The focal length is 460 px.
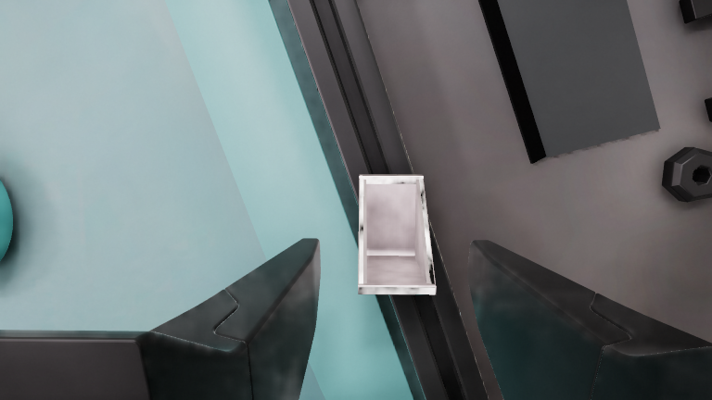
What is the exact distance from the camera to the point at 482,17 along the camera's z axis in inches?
5.93

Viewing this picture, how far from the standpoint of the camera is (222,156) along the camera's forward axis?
6.07 inches

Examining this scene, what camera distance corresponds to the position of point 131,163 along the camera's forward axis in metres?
0.154

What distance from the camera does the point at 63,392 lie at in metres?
0.037

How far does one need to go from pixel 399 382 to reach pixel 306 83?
0.355 feet

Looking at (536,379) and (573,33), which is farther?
(573,33)

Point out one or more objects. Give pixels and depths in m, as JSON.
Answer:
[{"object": "black knob", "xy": [676, 164], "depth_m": 0.151}, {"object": "bracket", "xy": [400, 265], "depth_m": 0.125}]

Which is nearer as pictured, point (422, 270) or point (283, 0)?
point (422, 270)

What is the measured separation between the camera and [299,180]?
0.151 metres

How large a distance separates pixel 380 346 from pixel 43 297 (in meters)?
0.119

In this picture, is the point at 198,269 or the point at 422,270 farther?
the point at 198,269

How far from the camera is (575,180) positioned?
157 millimetres

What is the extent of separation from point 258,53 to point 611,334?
0.125 meters

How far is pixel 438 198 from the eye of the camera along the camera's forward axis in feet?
0.517

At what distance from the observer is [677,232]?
0.524 ft

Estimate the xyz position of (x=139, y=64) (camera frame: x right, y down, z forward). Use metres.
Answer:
(-0.071, -0.045, 0.150)

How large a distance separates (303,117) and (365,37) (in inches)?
1.23

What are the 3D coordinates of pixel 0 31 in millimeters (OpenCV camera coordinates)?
(-116, -55, 149)
